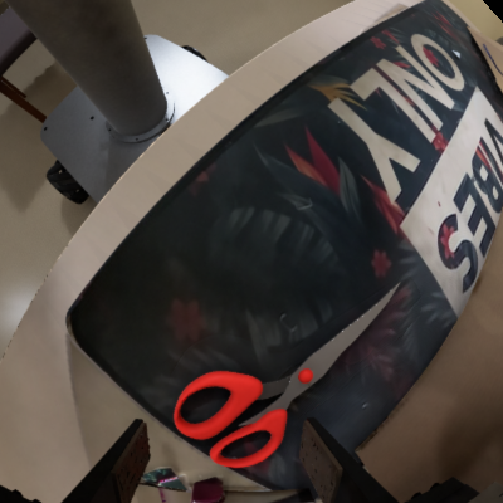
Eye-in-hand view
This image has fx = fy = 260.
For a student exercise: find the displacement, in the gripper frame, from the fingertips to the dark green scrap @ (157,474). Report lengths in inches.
1.8 inches left, then 2.0 inches down, then 1.2 inches forward
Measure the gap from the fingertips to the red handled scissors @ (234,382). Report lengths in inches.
1.3 inches
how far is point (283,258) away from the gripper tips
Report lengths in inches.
4.0 inches
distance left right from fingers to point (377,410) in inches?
4.1 inches right
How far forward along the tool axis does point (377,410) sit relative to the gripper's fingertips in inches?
0.9 inches
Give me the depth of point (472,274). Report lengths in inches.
5.0 inches
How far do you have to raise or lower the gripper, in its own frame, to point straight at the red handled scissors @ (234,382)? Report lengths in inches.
1.3 inches up
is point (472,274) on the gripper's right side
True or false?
true
